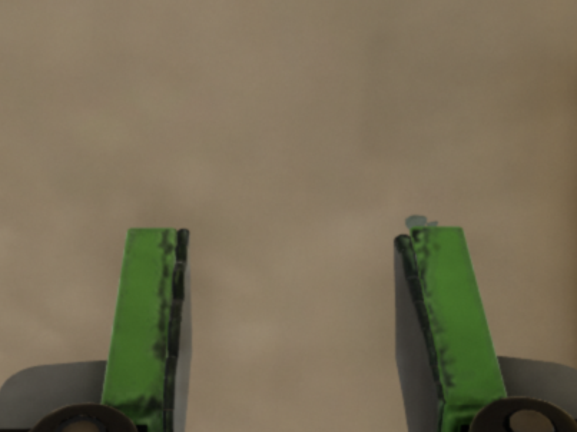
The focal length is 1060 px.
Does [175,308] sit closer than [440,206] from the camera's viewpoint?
Yes

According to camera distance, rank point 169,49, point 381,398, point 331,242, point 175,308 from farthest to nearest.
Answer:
point 381,398, point 331,242, point 169,49, point 175,308

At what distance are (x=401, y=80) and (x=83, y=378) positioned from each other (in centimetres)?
8.0

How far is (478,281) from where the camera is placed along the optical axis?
19.8 centimetres

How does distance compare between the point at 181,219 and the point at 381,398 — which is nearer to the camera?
the point at 181,219

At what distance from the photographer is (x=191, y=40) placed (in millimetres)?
171

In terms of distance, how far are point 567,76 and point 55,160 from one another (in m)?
0.088

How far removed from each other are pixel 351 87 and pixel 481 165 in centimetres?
2.8

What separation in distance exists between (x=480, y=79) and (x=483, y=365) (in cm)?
7.0

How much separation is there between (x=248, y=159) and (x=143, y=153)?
0.71 inches

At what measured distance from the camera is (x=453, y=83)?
6.95 inches

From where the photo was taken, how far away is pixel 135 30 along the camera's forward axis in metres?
0.170

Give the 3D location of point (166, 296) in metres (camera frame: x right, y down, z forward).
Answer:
(-0.015, 0.010, 0.131)

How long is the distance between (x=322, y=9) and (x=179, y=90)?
27 mm

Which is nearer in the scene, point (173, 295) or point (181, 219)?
point (173, 295)

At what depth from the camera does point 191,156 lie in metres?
0.182

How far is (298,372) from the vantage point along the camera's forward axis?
0.208 m

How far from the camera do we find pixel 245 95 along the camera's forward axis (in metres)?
0.176

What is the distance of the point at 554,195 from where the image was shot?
7.43 inches

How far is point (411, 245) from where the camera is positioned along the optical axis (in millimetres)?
141

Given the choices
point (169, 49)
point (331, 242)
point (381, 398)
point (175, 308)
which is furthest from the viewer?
point (381, 398)

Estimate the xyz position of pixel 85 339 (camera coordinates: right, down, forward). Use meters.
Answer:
(-0.039, 0.024, 0.203)

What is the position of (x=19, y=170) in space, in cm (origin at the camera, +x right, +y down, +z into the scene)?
(-4.7, -0.8, 18.3)
